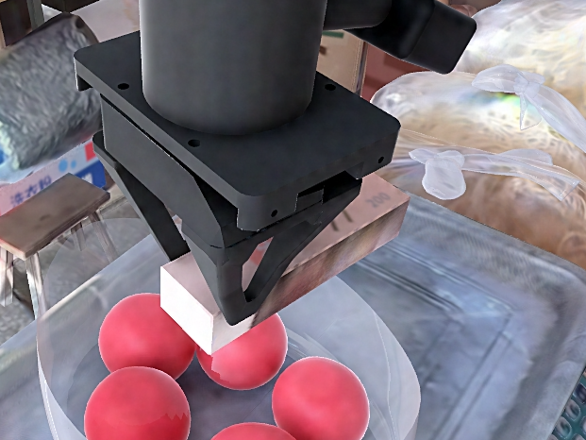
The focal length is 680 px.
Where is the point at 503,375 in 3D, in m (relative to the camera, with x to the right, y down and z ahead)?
(0.133, 0.101, 0.457)

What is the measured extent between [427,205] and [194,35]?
0.392 meters

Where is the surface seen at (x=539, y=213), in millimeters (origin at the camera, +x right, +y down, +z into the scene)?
(204, -3, 615)

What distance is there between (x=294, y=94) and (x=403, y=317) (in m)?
0.304

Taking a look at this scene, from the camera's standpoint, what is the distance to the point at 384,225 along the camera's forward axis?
0.342m

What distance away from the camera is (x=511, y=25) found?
0.896 m

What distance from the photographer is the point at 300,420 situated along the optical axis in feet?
1.200

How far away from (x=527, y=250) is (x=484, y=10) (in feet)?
1.686

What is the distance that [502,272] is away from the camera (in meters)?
0.529

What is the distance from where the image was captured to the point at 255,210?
193 mm

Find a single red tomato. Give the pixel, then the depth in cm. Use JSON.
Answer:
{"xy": [155, 408], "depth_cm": 34.5}

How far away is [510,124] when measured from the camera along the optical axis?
768 mm

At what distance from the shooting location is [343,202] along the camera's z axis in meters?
0.248

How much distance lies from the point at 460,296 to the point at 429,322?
38 mm

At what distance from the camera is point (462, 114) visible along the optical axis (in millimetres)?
785

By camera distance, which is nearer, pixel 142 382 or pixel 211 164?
pixel 211 164

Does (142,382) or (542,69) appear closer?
(142,382)

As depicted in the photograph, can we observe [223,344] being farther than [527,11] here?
No
